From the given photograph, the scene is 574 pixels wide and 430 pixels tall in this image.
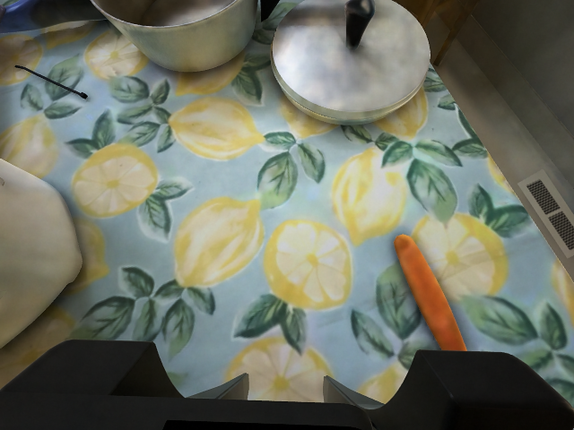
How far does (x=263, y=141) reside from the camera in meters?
0.224

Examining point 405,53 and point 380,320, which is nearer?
point 380,320

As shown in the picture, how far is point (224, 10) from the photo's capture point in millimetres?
195

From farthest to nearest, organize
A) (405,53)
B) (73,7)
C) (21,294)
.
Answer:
(73,7), (405,53), (21,294)

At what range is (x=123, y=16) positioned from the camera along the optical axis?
0.245 metres

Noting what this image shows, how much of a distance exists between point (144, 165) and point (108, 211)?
0.052 meters

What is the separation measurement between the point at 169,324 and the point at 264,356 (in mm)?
79

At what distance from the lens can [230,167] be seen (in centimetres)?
21.8

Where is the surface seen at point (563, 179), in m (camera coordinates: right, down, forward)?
(1.191, -0.152, 1.005)

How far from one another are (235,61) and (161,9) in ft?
0.388

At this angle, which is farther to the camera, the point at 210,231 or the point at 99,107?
the point at 99,107

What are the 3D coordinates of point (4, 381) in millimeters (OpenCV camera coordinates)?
(-212, 125, 175)

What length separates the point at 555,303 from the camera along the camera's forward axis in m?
0.181

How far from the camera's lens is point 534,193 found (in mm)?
979

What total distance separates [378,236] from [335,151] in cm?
8.7

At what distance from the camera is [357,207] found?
206 mm

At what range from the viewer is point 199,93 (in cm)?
24.0
